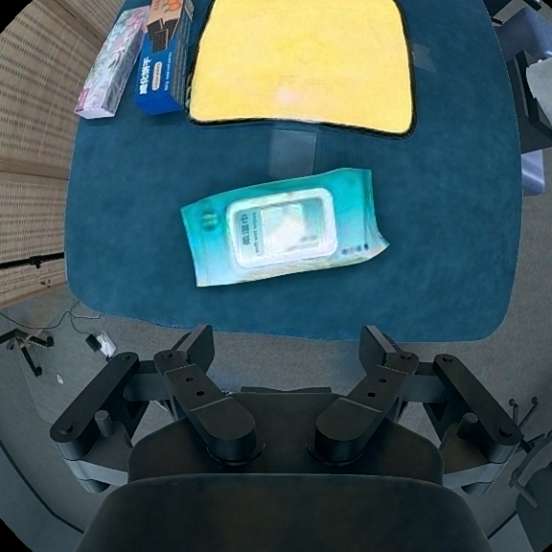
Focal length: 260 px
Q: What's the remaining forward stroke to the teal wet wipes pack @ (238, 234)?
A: 106 mm
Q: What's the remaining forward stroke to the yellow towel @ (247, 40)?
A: 153 mm
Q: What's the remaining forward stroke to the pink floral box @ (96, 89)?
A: 122 mm
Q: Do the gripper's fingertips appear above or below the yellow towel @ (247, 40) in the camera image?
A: below
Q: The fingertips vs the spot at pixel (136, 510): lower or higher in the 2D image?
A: higher
